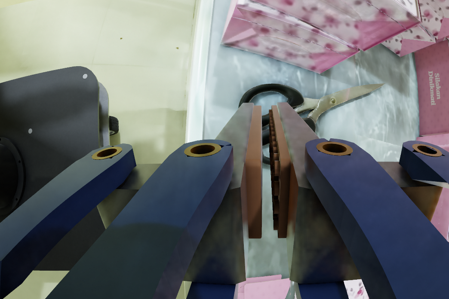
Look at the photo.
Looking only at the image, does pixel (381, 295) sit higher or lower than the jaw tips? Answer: lower
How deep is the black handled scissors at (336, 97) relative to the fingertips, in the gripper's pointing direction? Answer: 18.5 cm
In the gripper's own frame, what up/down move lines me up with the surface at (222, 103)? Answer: 1.9 cm down
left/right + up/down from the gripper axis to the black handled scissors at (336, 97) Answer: 8.4 cm right, 1.4 cm down
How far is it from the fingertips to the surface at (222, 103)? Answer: 15.1 cm
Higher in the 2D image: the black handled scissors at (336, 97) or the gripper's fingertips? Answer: the black handled scissors at (336, 97)
